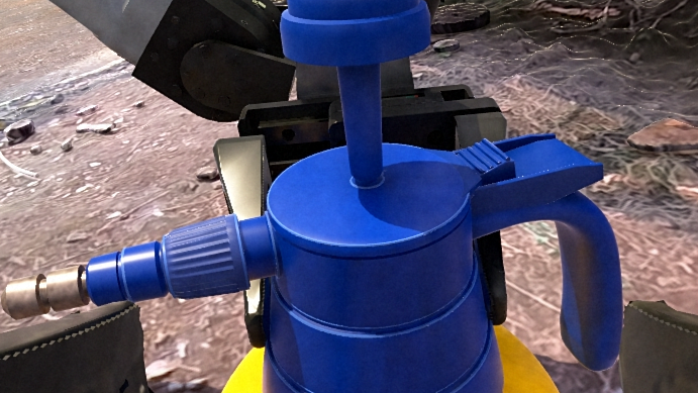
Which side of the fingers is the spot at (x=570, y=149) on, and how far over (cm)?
Roughly 6.1 cm to the right.
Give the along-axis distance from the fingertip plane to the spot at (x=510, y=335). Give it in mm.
Around 110 mm to go.
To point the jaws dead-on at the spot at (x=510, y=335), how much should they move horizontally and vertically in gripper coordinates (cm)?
Go 5.3 cm to the right and 7.0 cm down.
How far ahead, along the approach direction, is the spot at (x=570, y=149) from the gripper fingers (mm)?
Around 91 mm forward.
